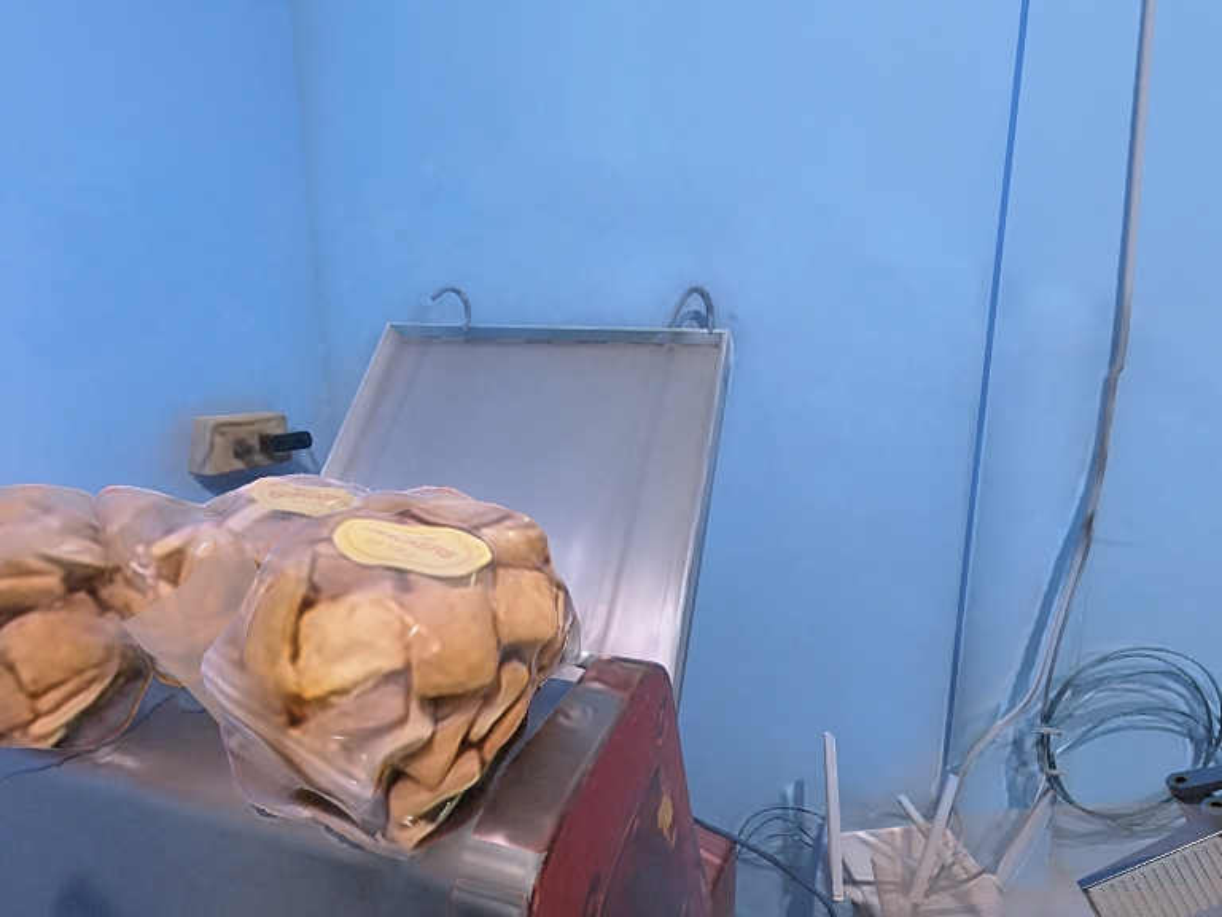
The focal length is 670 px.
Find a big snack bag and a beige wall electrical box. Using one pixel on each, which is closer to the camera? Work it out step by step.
Big snack bag: at (398, 626), depth ≈ 22.4 cm
Beige wall electrical box: at (221, 438), depth ≈ 88.1 cm
Comparison: 22.4 < 88.1
Closer to the camera: big snack bag
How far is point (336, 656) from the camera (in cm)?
22.1
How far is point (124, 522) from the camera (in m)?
0.315
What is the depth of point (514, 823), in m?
0.246
